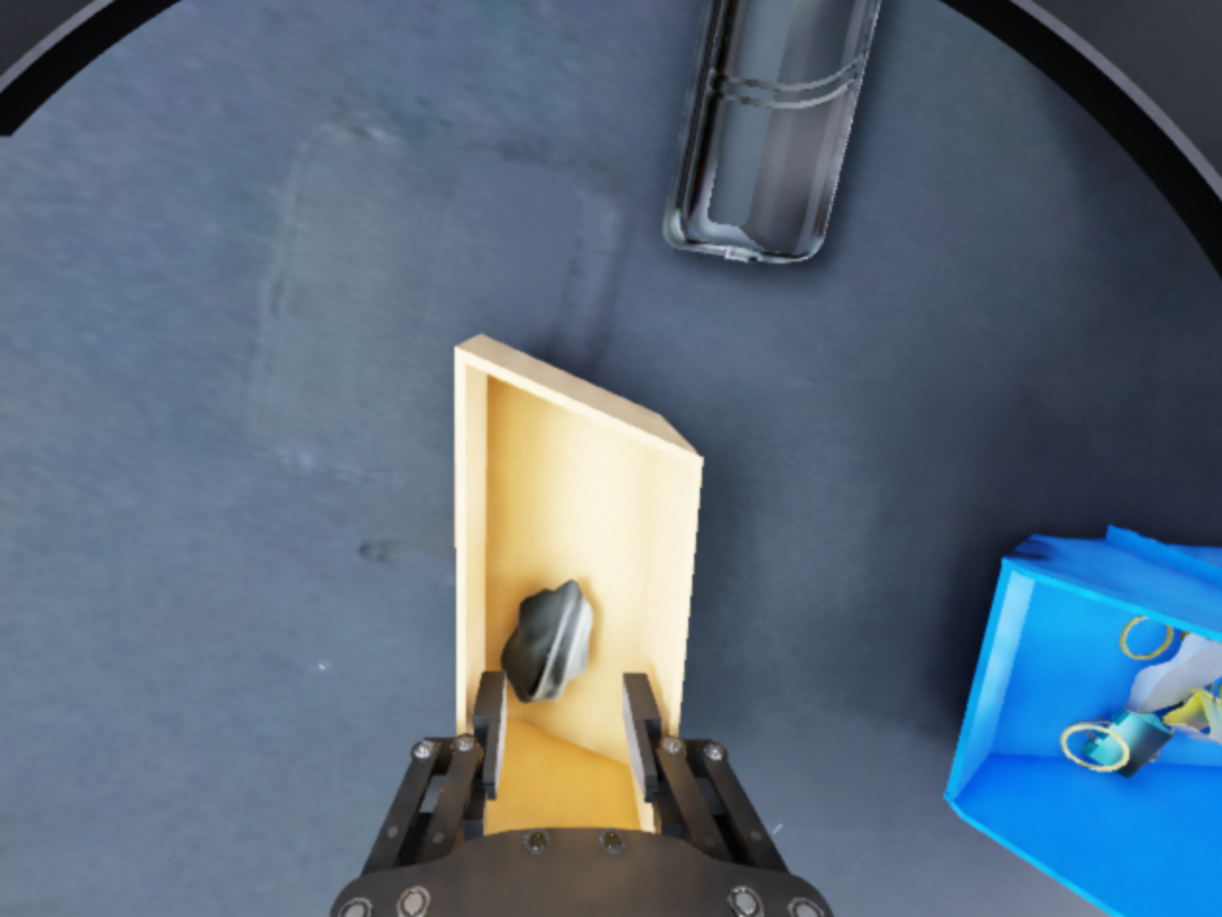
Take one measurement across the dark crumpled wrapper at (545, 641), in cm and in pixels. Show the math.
Physical span ≈ 2.7 cm
Edges: (510, 636), (587, 647)
Span in pixels = √((587 − 510)² + (647 − 636)²) = 78 px
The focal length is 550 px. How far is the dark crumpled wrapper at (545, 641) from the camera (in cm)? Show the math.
Depth = focal length × physical span / span in pixels = 550 × 2.7 / 78 = 19.0 cm
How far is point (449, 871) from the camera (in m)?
0.106
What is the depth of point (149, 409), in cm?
21.0
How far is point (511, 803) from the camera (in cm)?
17.4
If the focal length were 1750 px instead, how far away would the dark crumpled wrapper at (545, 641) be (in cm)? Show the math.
Depth = focal length × physical span / span in pixels = 1750 × 2.7 / 78 = 60.6 cm
